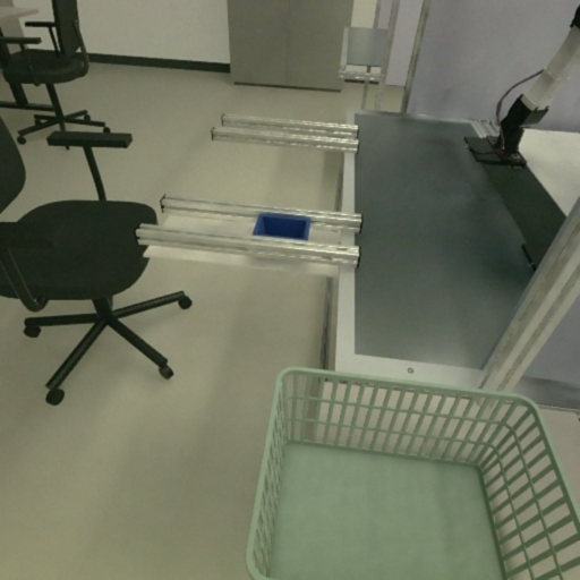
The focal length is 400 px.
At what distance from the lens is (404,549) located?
411mm

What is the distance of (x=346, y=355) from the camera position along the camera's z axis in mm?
600

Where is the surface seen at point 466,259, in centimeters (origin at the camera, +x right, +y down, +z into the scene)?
(35.0, -6.0, 79.5)

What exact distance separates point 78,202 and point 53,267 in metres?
0.386

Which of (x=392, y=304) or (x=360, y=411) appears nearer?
(x=360, y=411)

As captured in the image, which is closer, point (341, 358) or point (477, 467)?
point (477, 467)

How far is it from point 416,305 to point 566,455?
11.49 inches

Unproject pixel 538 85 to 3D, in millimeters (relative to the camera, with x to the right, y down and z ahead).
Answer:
(653, -537, 1053)

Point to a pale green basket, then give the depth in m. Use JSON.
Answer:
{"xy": [374, 525], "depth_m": 0.427}

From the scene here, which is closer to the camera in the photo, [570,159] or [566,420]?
[566,420]

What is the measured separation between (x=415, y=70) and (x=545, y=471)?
1.368 m

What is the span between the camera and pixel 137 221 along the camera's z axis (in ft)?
4.482

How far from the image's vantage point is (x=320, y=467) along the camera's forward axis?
0.472m

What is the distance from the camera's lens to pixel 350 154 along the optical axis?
115.9 cm

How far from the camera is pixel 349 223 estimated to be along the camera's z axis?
0.838 metres

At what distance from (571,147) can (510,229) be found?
0.653 metres

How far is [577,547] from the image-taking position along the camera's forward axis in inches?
16.59

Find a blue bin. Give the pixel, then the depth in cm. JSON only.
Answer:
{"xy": [299, 225], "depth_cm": 83.8}

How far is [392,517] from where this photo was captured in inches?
17.08
